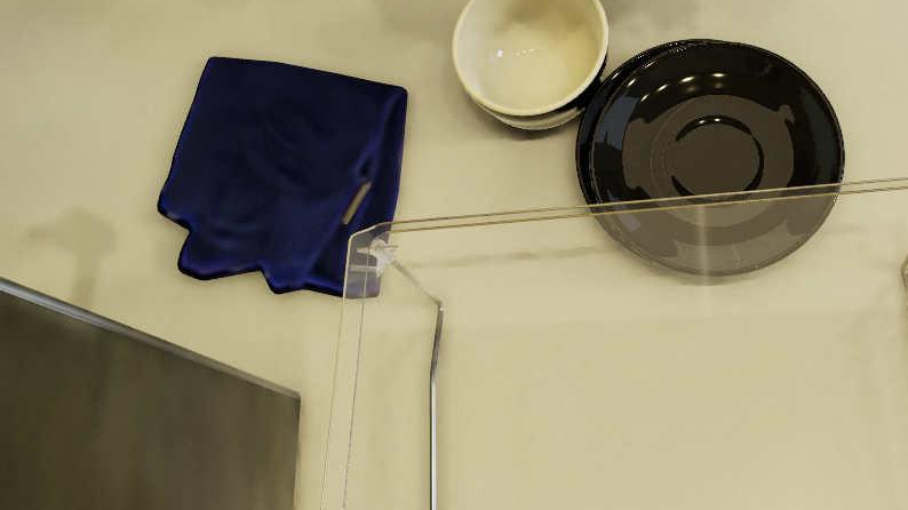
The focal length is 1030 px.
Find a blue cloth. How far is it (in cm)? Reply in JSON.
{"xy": [283, 160], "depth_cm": 70.6}
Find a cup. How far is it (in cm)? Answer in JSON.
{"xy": [517, 61], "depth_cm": 71.8}
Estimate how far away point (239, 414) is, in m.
0.56
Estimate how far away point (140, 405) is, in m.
0.46
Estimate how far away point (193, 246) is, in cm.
68.4
